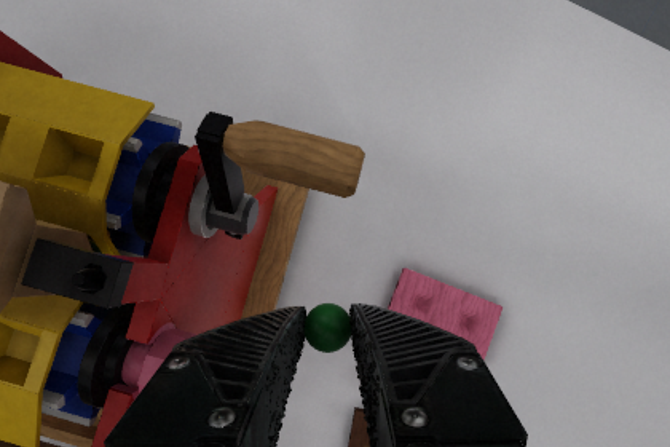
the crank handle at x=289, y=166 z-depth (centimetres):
14
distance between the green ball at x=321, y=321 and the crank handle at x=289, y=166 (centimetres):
6
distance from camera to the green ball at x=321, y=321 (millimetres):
140
